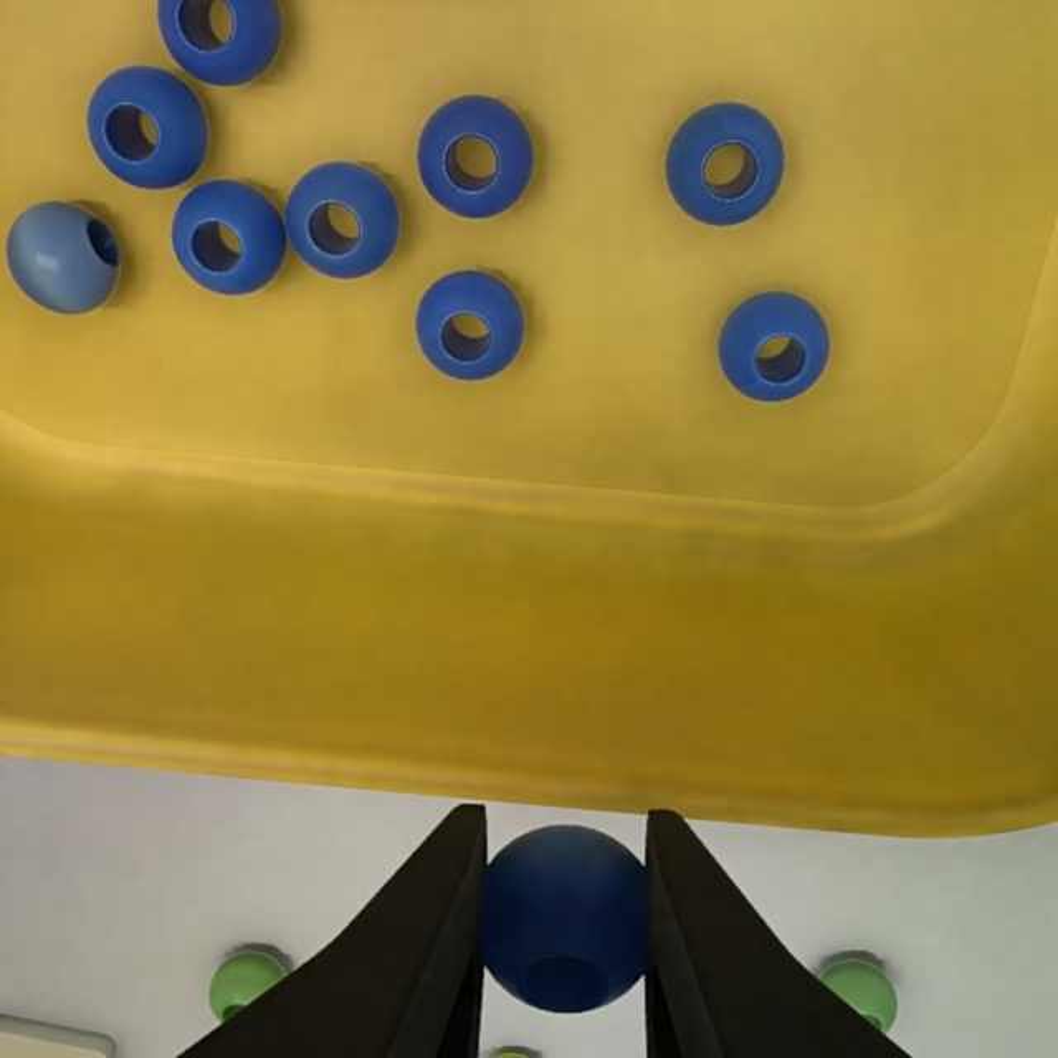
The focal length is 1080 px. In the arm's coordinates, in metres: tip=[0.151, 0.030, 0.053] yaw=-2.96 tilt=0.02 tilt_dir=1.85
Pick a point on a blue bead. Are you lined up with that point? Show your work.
Blue bead: at (204, 232)
Going straight down, the gripper lands at: (574, 467)
Offset right in the image ≈ -0.062 m
Offset up in the image ≈ 0.045 m
Image right, in the arm's axes = (cos(yaw), sin(yaw)) = (cos(-2.96), sin(-2.96)) = (-0.984, -0.181)
Image up, in the arm's axes = (-sin(yaw), cos(yaw)) = (0.181, -0.984)
Move = offset right × image right + offset up × image up = -0.062 × (-0.984, -0.181) + 0.045 × (0.181, -0.984) = (0.069, -0.033) m
New position = tip + move = (0.151, 0.030) + (0.069, -0.033) = (0.220, -0.003) m
Length of the move = √(0.069² + (-0.033)²) = 0.076 m
Lined up (within 0.02 m)? 0.076 ≥ 0.02, so no
